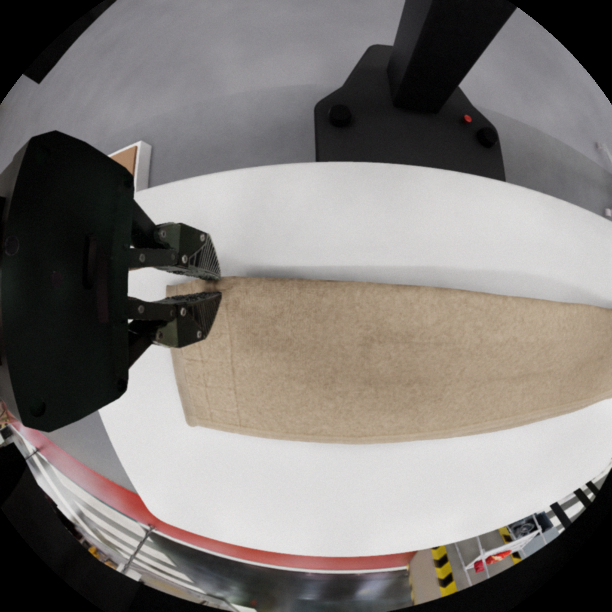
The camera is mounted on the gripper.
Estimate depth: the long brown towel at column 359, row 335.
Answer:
Maybe 206 mm.
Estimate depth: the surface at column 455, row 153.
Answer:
Maybe 559 mm.
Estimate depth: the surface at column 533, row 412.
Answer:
Maybe 211 mm.
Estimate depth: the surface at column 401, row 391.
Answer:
Maybe 215 mm.
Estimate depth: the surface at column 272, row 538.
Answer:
Maybe 301 mm.
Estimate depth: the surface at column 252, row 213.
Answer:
Maybe 211 mm.
